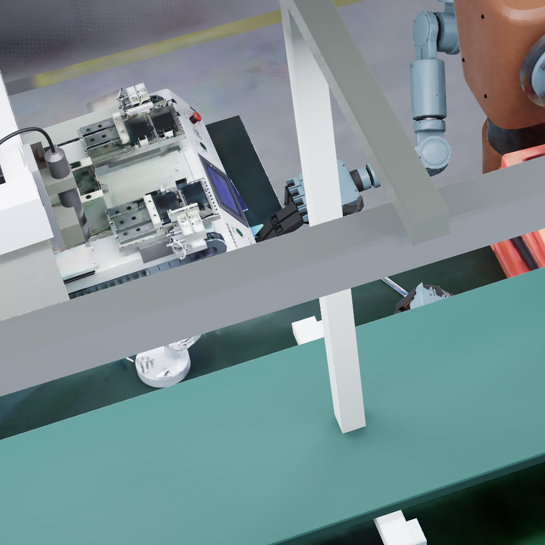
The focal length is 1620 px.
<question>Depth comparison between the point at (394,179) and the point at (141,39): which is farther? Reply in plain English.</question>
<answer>That would be the point at (141,39).</answer>
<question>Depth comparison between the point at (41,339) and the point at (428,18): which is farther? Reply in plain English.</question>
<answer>That would be the point at (428,18).</answer>
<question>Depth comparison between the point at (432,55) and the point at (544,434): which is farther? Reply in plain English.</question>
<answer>That would be the point at (432,55).</answer>
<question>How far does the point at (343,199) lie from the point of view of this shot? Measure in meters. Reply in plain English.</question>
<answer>The point at (343,199) sits about 2.90 m away.</answer>
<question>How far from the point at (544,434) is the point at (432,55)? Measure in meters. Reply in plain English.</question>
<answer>My estimate is 1.05 m.</answer>
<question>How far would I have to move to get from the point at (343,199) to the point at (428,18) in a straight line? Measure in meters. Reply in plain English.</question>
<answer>That's roughly 0.38 m.</answer>
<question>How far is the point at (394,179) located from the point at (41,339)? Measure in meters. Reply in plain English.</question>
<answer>Just about 0.33 m.</answer>
